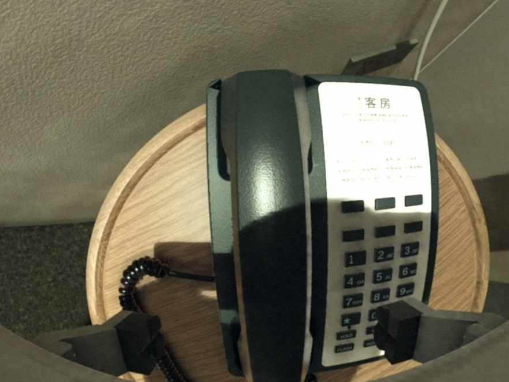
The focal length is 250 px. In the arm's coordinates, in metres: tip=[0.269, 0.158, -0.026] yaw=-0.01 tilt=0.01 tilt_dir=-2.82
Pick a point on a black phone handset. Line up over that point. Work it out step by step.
Black phone handset: pixel (266, 231)
Where the gripper would land: (268, 308)
Gap right in the picture: about 0.001 m
Gap up in the picture: about 0.036 m
Picture right, in the arm's axes = (cos(yaw), sin(yaw)) = (cos(-0.01), sin(-0.01)) = (1.000, -0.010)
Picture up, in the arm's axes = (-sin(yaw), cos(yaw)) = (0.010, 1.000)
Move = gap right * picture right + gap up * picture up = 0.001 * (1.000, -0.010) + 0.036 * (0.010, 1.000) = (0.001, 0.036) m
Goal = tip + move = (0.269, 0.158) + (0.001, 0.036) = (0.270, 0.194) m
Distance to move = sqrt(0.001^2 + 0.036^2) = 0.036 m
Lined up to begin with (within 0.02 m)? 0.036 >= 0.02, so no
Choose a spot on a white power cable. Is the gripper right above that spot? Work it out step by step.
White power cable: pixel (430, 30)
Where the gripper would land: (268, 308)
Gap right in the picture: about 0.220 m
Gap up in the picture: about 0.242 m
Picture right, in the arm's axes = (cos(yaw), sin(yaw)) = (cos(-0.01), sin(-0.01)) = (1.000, -0.010)
Picture up, in the arm's axes = (-sin(yaw), cos(yaw)) = (0.010, 1.000)
Move = gap right * picture right + gap up * picture up = 0.220 * (1.000, -0.010) + 0.242 * (0.010, 1.000) = (0.222, 0.240) m
Goal = tip + move = (0.269, 0.158) + (0.222, 0.240) = (0.491, 0.398) m
Distance to move = sqrt(0.222^2 + 0.240^2) = 0.327 m
Lined up (within 0.02 m)? 0.327 >= 0.02, so no
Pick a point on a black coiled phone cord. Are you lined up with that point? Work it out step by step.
Black coiled phone cord: pixel (142, 263)
Where the gripper would land: (268, 308)
Gap right in the picture: about -0.093 m
Gap up in the picture: about 0.003 m
Picture right, in the arm's axes = (cos(yaw), sin(yaw)) = (cos(-0.01), sin(-0.01)) = (1.000, -0.010)
Picture up, in the arm's axes = (-sin(yaw), cos(yaw)) = (0.010, 1.000)
Move = gap right * picture right + gap up * picture up = -0.093 * (1.000, -0.010) + 0.003 * (0.010, 1.000) = (-0.093, 0.004) m
Goal = tip + move = (0.269, 0.158) + (-0.093, 0.004) = (0.176, 0.162) m
Distance to move = sqrt((-0.093)^2 + 0.004^2) = 0.093 m
Lined up (within 0.02 m)? 0.093 >= 0.02, so no
